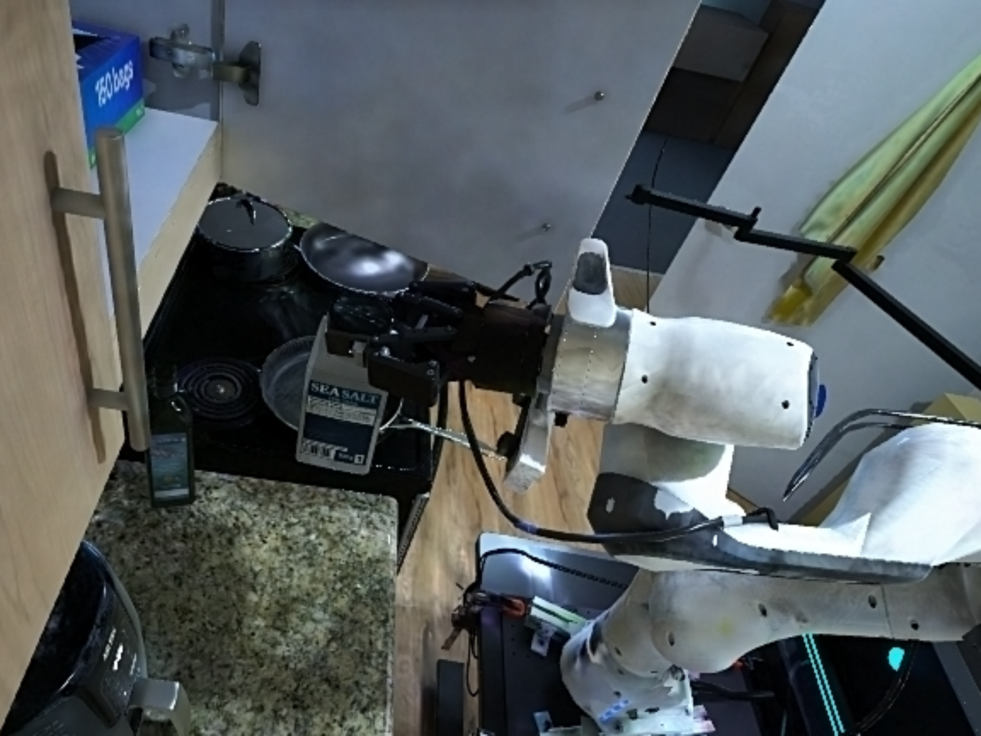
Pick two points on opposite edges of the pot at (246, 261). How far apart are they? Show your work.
Physical size ≈ 19.8 cm
Opposite edges: (196, 254), (285, 259)
Size in the image = √((285 - 196)² + (259 - 254)²) = 89 px
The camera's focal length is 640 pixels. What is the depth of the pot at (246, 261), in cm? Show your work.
Depth = focal length · physical size / size in the image = 640 · 19.8 / 89 = 142.4 cm
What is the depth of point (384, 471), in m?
1.16
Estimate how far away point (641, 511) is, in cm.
47.9
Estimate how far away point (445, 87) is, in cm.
58.5
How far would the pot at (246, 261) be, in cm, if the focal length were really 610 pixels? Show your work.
Depth = focal length · physical size / size in the image = 610 · 19.8 / 89 = 135.7 cm
